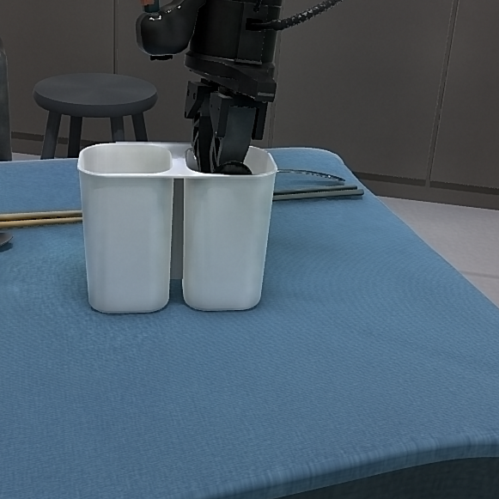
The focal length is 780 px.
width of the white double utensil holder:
148 mm.
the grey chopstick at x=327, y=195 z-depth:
904 mm.
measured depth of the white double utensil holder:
609 mm.
